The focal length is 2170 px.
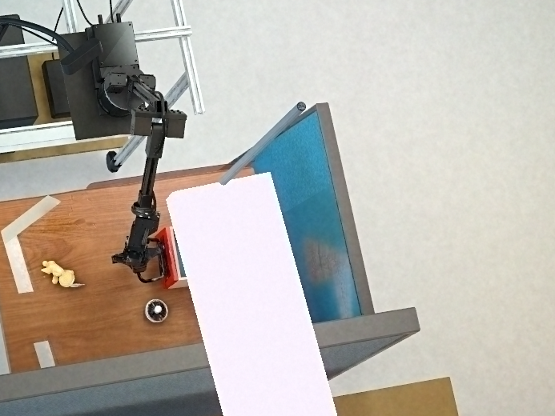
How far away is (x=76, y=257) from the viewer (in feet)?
14.734

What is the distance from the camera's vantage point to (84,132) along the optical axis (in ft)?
14.869

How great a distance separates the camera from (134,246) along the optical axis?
4.316 metres

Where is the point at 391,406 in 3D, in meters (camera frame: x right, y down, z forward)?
(0.246, 0.430, 4.687)

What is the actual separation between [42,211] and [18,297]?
19.0cm

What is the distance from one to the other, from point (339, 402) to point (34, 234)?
0.752 metres

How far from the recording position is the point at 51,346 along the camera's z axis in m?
4.429

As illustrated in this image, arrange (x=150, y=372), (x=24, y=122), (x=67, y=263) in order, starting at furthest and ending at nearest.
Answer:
1. (x=24, y=122)
2. (x=67, y=263)
3. (x=150, y=372)

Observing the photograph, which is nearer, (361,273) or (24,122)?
(361,273)

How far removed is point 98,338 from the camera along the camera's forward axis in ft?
14.638

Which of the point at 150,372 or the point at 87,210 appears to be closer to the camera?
the point at 150,372

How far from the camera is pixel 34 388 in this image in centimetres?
413.2

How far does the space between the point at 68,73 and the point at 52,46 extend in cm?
40.5

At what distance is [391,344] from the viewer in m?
4.512

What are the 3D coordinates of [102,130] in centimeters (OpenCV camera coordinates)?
(-36.8, -16.4, 454.5)

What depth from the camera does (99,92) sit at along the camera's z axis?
14.888 feet

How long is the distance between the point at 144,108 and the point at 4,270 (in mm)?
488
